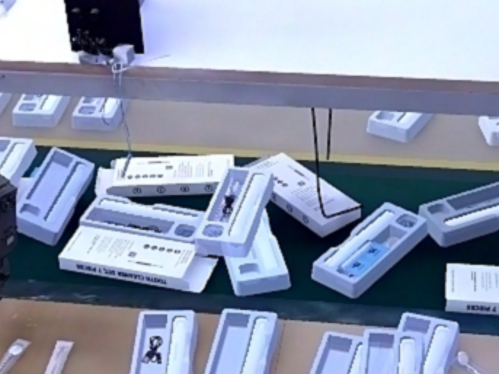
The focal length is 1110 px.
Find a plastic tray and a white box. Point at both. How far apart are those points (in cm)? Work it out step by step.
Plastic tray: at (150, 325), depth ≈ 188.8 cm
White box: at (105, 251), depth ≈ 203.5 cm
Gap across the image ≈ 15.4 cm
Depth gap = 203.5 − 188.8 = 14.7 cm
Total distance = √(gap across the image² + depth gap²) = √(15.4² + 14.7²) = 21.3 cm
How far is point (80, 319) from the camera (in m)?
1.921
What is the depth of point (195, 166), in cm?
224.3
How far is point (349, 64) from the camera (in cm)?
168.7
